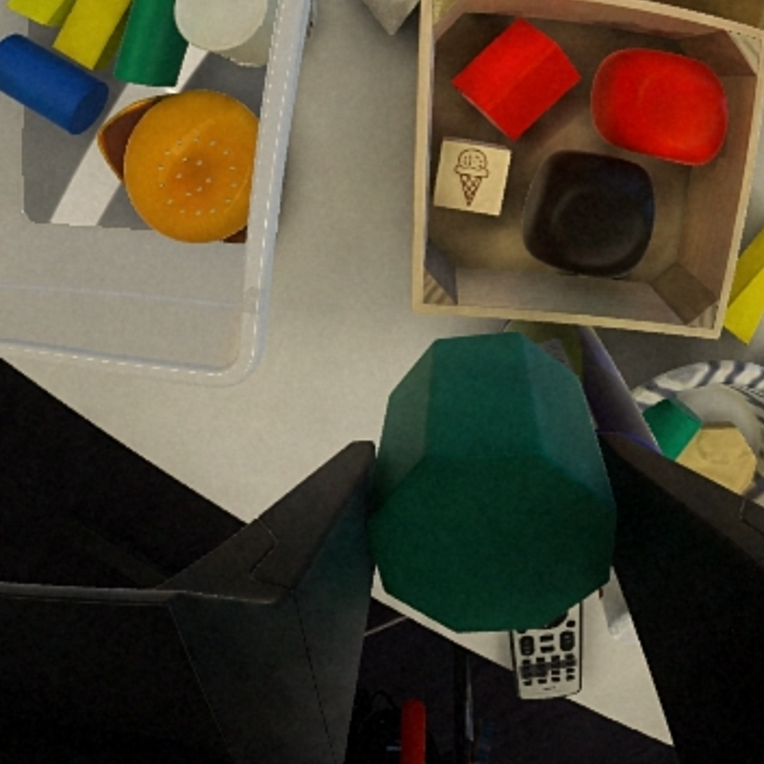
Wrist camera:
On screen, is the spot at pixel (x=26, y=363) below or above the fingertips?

Above.

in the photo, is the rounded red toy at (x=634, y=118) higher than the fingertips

Yes.

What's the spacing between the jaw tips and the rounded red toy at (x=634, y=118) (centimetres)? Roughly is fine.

18 cm.

